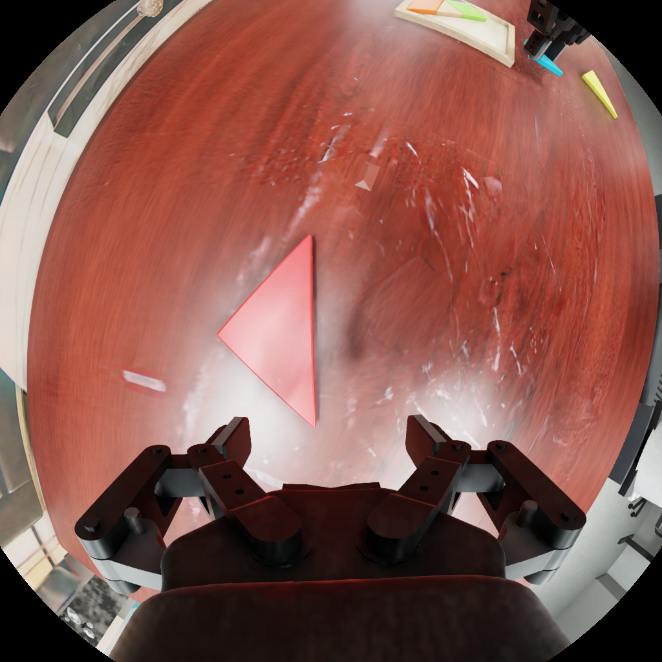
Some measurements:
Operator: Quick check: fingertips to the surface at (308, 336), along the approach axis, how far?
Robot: 3.7 centimetres.
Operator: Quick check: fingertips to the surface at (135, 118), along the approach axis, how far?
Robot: 5.2 centimetres.
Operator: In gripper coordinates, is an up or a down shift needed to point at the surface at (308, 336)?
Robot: Up.
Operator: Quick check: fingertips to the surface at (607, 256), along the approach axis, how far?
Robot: 4.4 centimetres.
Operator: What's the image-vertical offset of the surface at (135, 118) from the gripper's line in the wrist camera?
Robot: Up by 27.8 centimetres.
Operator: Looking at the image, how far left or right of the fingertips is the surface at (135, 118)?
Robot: Left by 20.6 centimetres.
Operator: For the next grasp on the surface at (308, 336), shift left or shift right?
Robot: Left.
